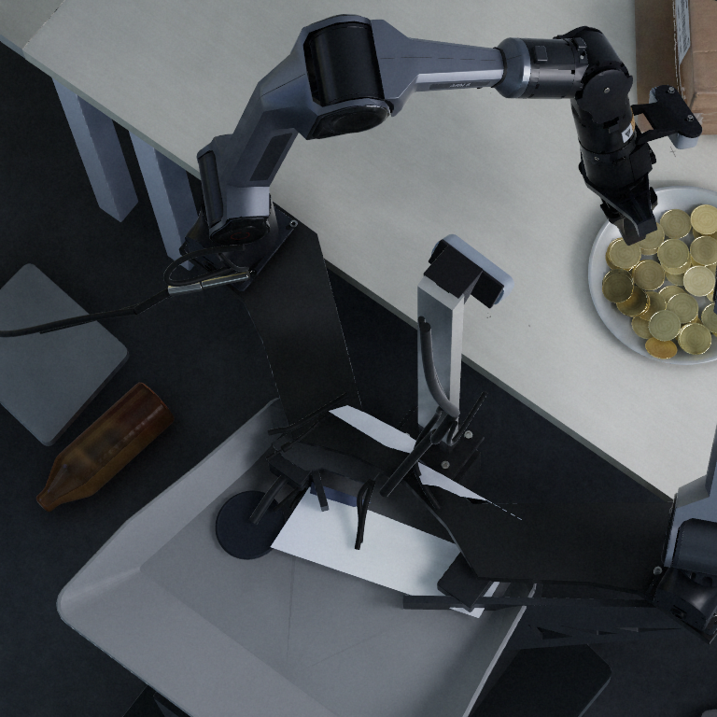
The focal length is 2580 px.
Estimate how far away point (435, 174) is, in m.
2.78
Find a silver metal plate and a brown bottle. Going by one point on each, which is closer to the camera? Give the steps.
Silver metal plate: at (629, 339), depth: about 271.2 cm
Brown bottle: at (84, 481), depth: about 338.2 cm
Compare the depths: 271.2 < 338.2
Closer to the camera: silver metal plate
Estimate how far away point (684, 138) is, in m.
2.55
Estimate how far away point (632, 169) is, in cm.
255.2
